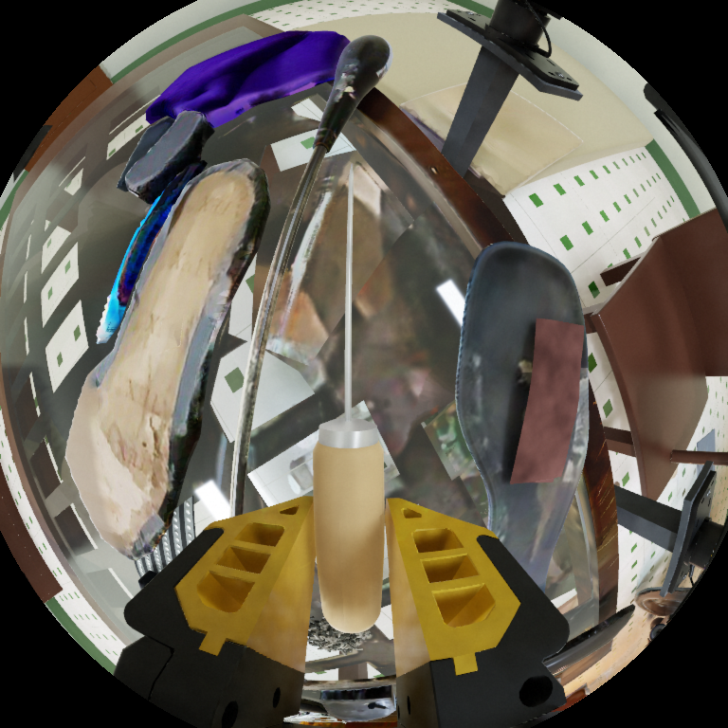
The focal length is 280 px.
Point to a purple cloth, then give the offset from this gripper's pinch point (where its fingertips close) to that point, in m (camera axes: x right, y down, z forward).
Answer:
(280, 71), offset (-0.050, -0.240, 0.014)

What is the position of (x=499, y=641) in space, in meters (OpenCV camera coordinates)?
(0.022, 0.044, 0.024)

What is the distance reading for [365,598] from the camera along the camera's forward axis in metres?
0.068

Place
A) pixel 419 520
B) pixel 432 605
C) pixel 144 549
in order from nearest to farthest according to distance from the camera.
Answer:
pixel 432 605, pixel 419 520, pixel 144 549

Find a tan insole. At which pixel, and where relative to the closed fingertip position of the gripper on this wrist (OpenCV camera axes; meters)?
[112,435], offset (-0.118, -0.014, 0.005)

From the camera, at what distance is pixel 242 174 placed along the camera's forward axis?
103mm

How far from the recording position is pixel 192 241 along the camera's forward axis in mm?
100

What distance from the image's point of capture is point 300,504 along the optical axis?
76mm

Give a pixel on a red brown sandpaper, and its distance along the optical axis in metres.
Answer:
[537, 450], 0.100 metres

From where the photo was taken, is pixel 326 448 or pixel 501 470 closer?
pixel 326 448

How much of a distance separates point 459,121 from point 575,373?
1.447 ft

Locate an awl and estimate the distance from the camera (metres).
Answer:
(347, 506), 0.068 metres

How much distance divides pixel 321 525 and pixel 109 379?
120 millimetres

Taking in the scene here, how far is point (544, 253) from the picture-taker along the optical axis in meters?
0.092

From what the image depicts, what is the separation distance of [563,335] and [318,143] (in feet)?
0.466

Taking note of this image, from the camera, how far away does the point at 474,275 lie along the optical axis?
0.095 m

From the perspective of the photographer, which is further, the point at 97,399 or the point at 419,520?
the point at 97,399

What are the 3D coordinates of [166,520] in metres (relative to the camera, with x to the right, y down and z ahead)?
(-0.098, 0.078, 0.096)

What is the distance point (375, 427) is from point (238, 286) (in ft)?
0.274

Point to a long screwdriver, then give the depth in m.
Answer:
[367, 61], 0.093 m

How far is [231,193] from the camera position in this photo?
102 millimetres

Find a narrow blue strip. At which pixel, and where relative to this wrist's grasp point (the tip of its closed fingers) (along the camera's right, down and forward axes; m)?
(134, 261), offset (-0.116, -0.103, 0.016)

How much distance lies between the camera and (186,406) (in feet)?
0.329
